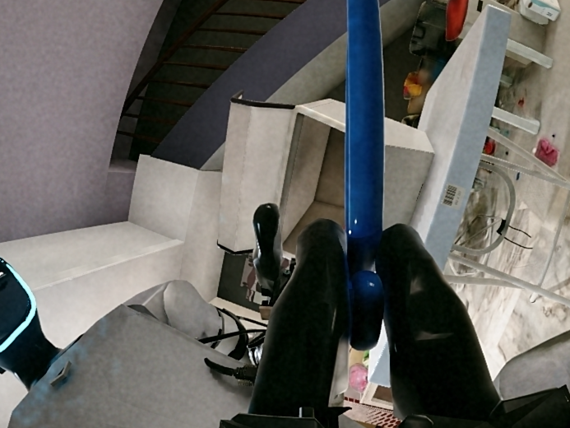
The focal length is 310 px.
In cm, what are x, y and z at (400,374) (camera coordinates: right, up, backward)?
(1.9, -2.8, -4.6)

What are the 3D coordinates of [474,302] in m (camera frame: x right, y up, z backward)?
(1.155, -0.548, -1.607)

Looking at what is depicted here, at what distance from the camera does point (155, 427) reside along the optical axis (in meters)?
0.156

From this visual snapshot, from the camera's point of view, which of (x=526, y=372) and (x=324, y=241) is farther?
(x=526, y=372)

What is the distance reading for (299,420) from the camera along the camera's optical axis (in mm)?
23

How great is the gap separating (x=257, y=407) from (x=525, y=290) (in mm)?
1534

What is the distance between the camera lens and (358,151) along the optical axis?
2.50 inches

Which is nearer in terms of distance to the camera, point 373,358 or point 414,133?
point 373,358

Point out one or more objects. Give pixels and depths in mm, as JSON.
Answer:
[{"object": "blue hanger", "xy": [369, 55], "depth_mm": 60}]

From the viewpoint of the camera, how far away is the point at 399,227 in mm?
86

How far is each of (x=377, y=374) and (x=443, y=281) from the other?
22.64 inches

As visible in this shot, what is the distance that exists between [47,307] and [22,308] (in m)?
1.519

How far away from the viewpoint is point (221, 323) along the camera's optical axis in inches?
14.52

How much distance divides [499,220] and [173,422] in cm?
192.3

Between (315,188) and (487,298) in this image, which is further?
(487,298)

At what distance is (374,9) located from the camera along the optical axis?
0.060 metres

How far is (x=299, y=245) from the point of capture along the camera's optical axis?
0.085 meters

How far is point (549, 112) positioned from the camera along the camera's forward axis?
115.7 cm
